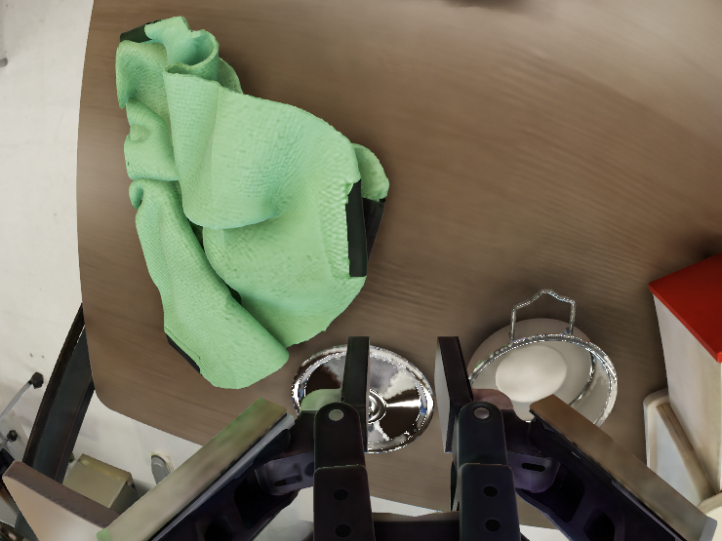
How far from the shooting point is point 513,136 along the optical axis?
212 millimetres

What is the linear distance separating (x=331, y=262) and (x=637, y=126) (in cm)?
17.7

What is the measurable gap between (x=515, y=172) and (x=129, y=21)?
235mm

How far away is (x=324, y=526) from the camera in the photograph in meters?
0.077

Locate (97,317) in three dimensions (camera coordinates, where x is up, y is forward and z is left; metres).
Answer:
(-0.033, 0.303, 0.203)

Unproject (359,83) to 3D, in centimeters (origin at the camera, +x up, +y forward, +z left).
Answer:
(9.4, 21.3, 0.1)

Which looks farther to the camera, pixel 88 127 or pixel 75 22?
pixel 75 22

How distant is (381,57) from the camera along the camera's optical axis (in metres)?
0.206

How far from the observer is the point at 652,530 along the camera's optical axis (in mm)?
70

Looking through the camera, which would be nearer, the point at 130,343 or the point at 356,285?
the point at 356,285

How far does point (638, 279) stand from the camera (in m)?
0.232

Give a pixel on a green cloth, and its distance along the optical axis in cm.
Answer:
(246, 261), 21.8 cm

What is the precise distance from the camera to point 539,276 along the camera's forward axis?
9.51 inches

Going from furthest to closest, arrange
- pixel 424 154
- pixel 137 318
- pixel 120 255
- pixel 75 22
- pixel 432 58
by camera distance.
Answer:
pixel 75 22
pixel 137 318
pixel 120 255
pixel 424 154
pixel 432 58

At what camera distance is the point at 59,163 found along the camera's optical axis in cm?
102.5

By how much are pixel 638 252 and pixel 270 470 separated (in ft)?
0.748

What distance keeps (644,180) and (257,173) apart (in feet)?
0.658

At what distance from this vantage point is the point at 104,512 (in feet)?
0.713
